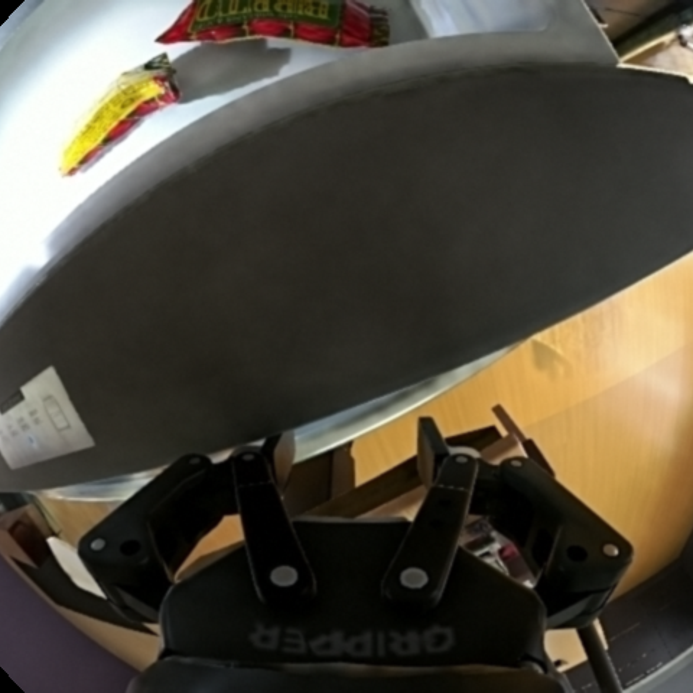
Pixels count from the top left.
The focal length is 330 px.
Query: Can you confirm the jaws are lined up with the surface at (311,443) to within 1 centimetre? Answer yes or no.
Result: no
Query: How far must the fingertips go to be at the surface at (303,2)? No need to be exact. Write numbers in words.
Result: twenty-eight centimetres
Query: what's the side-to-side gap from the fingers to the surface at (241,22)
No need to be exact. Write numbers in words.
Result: left by eight centimetres
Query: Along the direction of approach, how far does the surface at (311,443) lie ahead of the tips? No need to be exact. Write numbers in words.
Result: three centimetres
